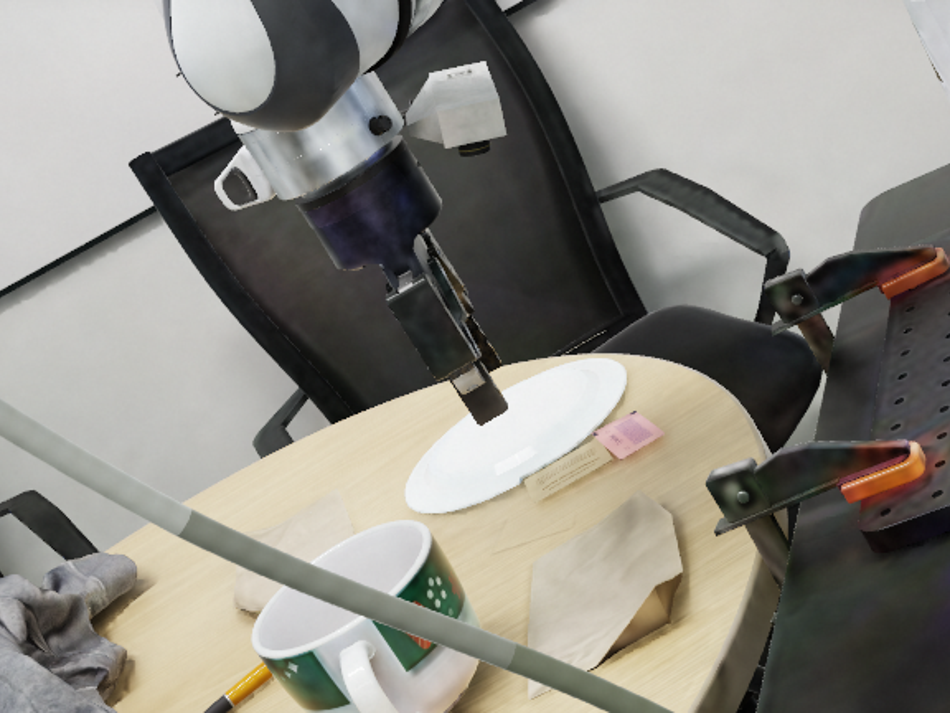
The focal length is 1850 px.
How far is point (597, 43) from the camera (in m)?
2.216
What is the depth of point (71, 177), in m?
2.293
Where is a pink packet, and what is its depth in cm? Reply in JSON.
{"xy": [630, 429], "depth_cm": 126.2}
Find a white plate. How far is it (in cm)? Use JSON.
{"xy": [561, 416], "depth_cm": 131.9}
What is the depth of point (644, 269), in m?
2.330
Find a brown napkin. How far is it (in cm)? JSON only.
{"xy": [609, 571], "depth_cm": 110.4}
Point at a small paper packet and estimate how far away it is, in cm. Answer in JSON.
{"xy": [597, 459], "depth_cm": 125.1}
